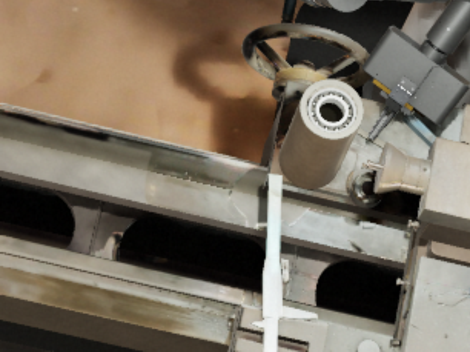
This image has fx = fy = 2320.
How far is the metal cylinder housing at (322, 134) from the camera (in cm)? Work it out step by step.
Physical size: about 8.9 cm
Edge pixels: (292, 120), (348, 147)
Apparent size = sqrt((348 - 292)^2 + (147 - 120)^2) = 62 px
Distance = focal length * physical size / apparent size = 2320 * 8.9 / 62 = 333.0 cm
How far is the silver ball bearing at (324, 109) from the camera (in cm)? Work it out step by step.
Physical size: about 7.1 cm
Edge pixels: (307, 109), (355, 109)
Apparent size = 355 - 307 = 48 px
Distance = focal length * physical size / apparent size = 2320 * 7.1 / 48 = 343.2 cm
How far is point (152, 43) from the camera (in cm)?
425.4
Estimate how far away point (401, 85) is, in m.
3.400
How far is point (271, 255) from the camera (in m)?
3.333
